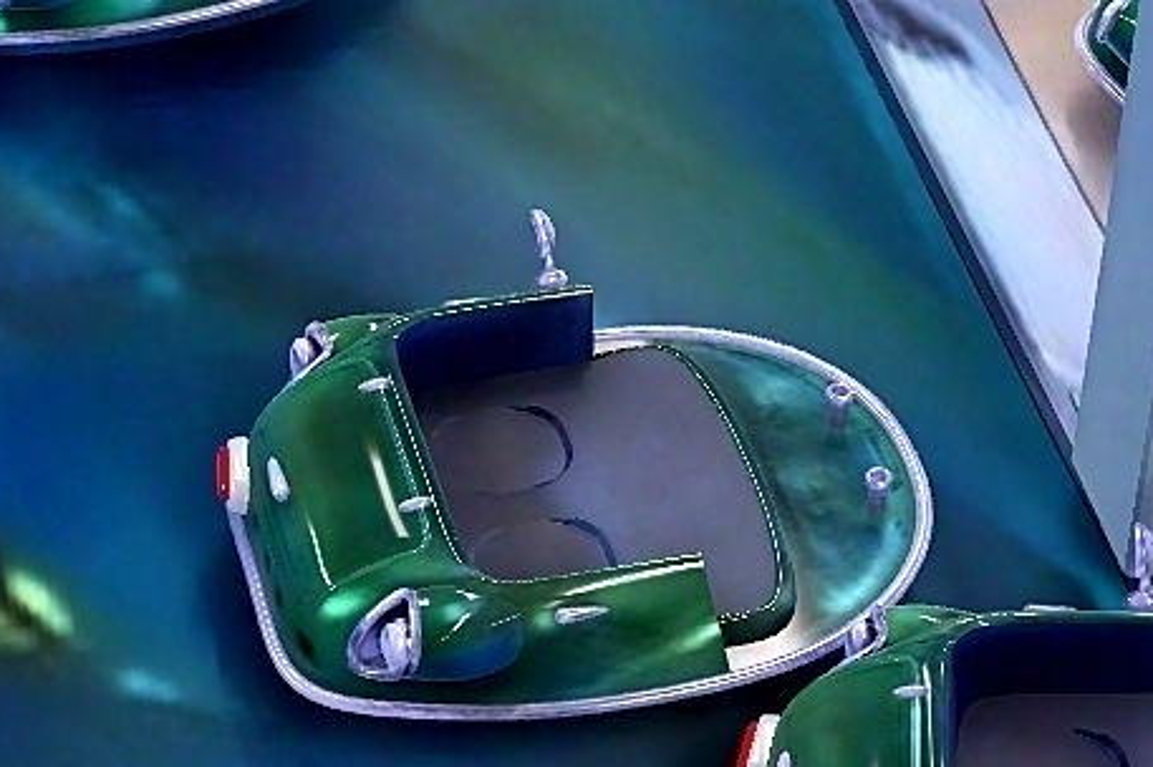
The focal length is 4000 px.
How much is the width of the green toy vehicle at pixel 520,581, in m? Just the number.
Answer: 0.174
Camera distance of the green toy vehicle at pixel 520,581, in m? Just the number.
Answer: 0.990
